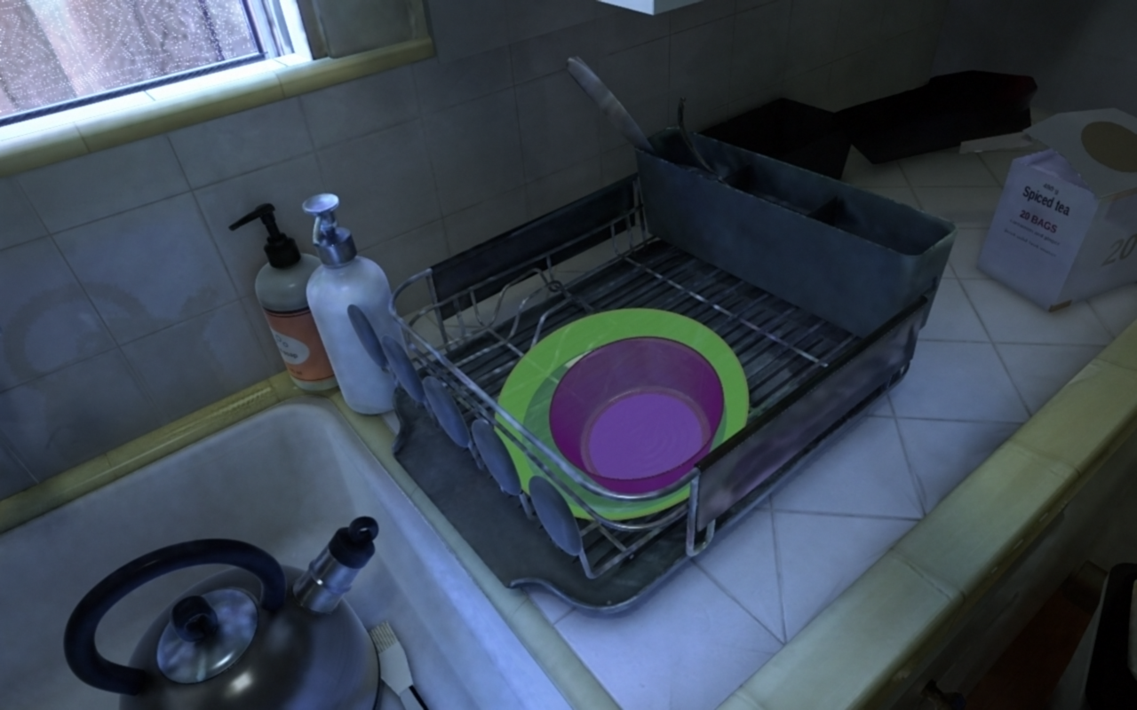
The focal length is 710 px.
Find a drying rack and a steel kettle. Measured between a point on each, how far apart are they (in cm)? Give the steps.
Drying rack: at (808, 284), depth: about 61.1 cm
Steel kettle: at (329, 650), depth: about 55.7 cm
Gap across the image: about 49.4 cm
Depth gap = 61.1 - 55.7 = 5.4 cm
Straight-line distance = sqrt(gap across the image^2 + depth gap^2) = sqrt(49.4^2 + 5.4^2) = 49.7 cm
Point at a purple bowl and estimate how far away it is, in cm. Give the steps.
Position in the image: (585, 406)
Opposite edges: (580, 469), (698, 351)
Apparent span = sqrt((698 - 580)^2 + (469 - 351)^2) = 167 px
True span: about 11.8 cm
Depth = focal length * true span / apparent span = 710 * 11.8 / 167 = 50.2 cm
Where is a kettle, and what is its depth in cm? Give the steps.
Position in the image: (219, 629)
Opposite edges: (169, 623), (246, 650)
Apparent span = sqrt((246 - 169)^2 + (650 - 623)^2) = 82 px
True span: about 5.8 cm
Depth = focal length * true span / apparent span = 710 * 5.8 / 82 = 50.2 cm
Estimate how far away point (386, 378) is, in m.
0.638
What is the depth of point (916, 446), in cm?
58.2
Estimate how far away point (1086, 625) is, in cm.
139.9
